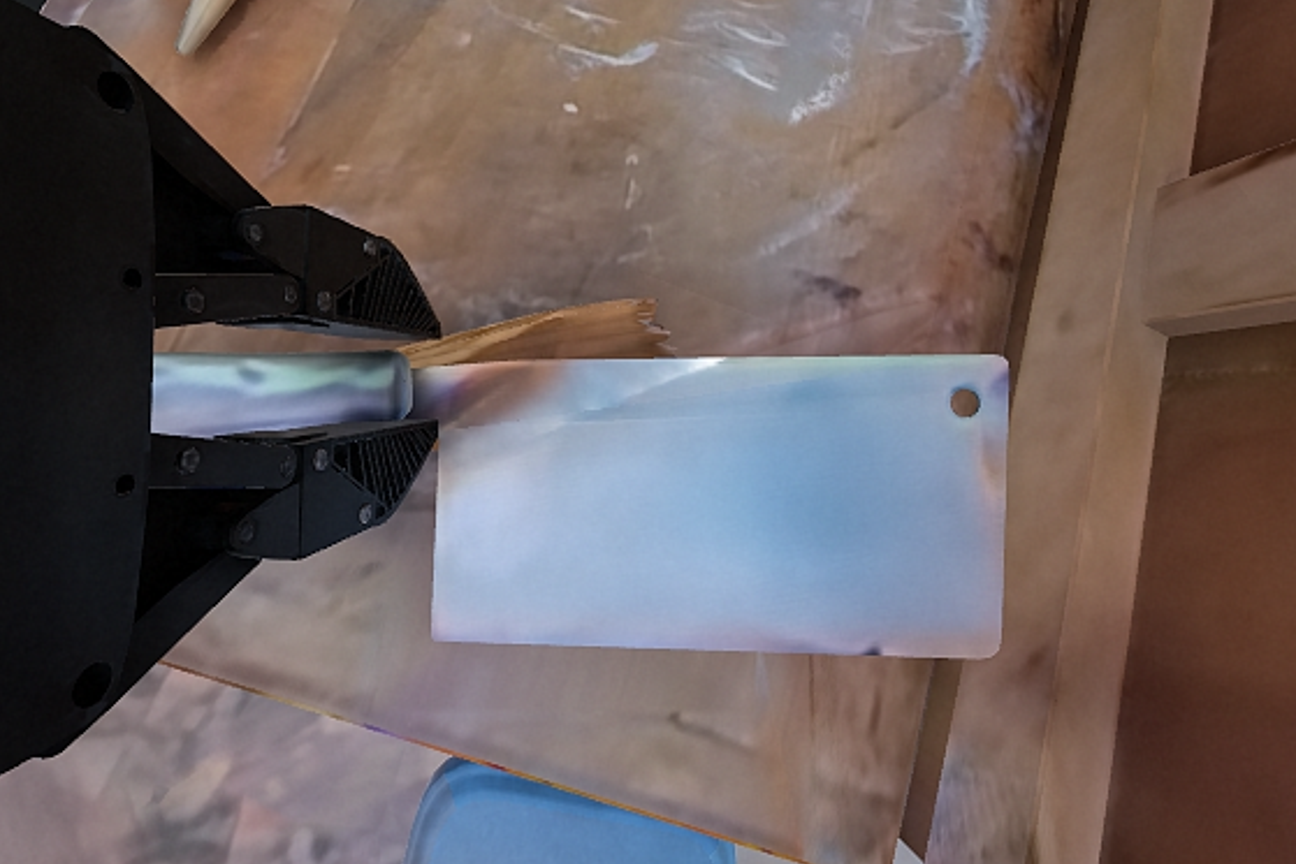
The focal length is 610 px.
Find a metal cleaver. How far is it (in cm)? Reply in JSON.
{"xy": [861, 522], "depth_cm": 18.4}
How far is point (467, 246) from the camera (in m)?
0.308
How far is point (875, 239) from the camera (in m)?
0.339
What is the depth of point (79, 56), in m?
0.067
